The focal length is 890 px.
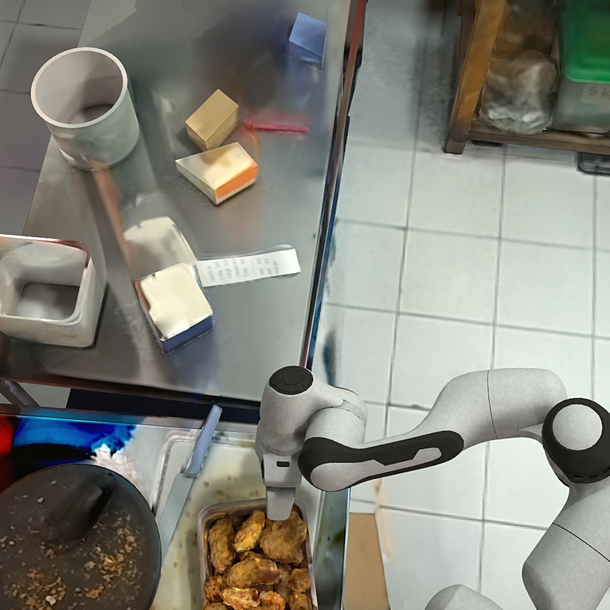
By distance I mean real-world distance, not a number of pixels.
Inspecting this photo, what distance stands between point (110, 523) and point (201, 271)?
55.6 cm

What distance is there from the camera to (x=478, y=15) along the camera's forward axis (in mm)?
2395

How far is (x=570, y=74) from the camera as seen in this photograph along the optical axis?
2.604 m

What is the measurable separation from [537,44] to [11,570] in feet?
7.395

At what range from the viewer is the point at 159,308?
69.38 inches

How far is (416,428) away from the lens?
4.481 ft

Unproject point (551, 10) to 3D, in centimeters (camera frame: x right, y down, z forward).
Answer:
(77.7, -92.9, 279.8)

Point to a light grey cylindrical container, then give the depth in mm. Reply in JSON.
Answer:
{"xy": [79, 86], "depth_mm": 1998}

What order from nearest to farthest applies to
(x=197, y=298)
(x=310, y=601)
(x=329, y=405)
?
(x=329, y=405), (x=310, y=601), (x=197, y=298)

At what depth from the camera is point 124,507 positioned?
1.616 m

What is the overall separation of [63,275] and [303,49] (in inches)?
30.21

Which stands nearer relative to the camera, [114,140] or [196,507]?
[196,507]

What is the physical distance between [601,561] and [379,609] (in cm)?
102.1

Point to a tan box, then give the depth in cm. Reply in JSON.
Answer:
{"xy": [222, 107], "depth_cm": 199.1}

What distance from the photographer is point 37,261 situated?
5.888 ft

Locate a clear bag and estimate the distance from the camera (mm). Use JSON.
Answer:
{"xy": [504, 106], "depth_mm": 2760}

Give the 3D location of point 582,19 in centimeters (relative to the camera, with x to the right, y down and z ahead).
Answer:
(83.9, -86.4, 268.5)

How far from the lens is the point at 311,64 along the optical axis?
2102 mm

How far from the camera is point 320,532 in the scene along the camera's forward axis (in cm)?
166.1

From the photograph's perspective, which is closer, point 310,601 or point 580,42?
point 310,601

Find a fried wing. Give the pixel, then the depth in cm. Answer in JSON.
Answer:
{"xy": [258, 573], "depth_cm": 154.8}
